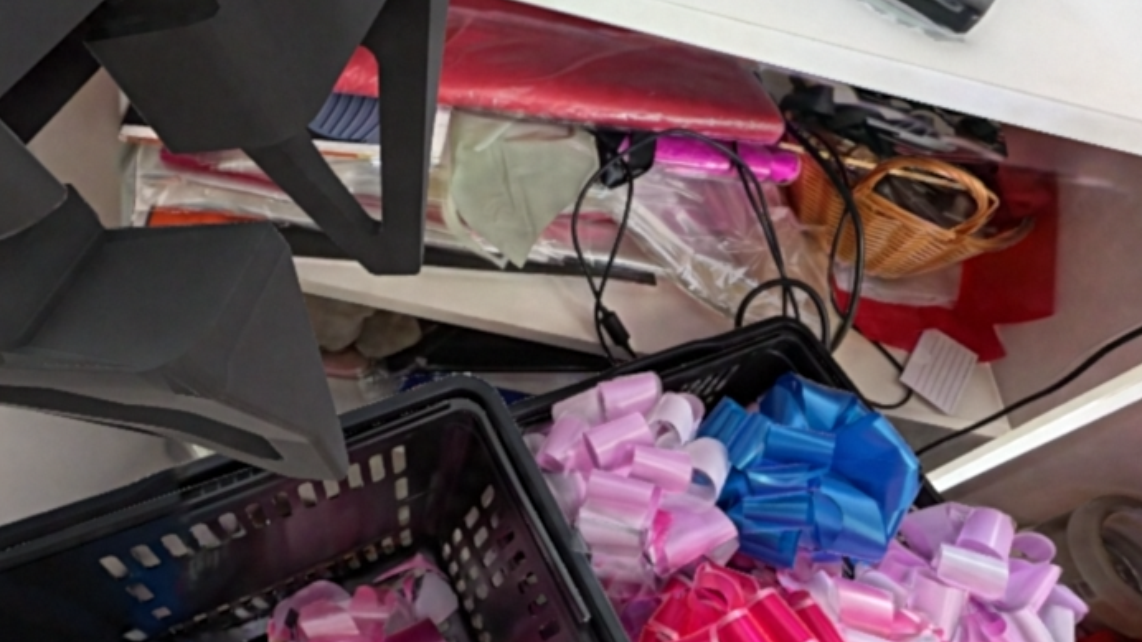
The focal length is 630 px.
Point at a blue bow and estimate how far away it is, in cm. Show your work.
Location: (840, 487)
Edge pixels: (774, 385), (850, 556)
Size in the image = √((850 − 774)² + (556 − 385)²) = 187 px
True size ≈ 10.8 cm
Depth = focal length × true size / size in the image = 630 × 10.8 / 187 = 36.4 cm
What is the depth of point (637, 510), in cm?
31.5
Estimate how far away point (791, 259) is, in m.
0.562
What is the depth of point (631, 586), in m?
0.332
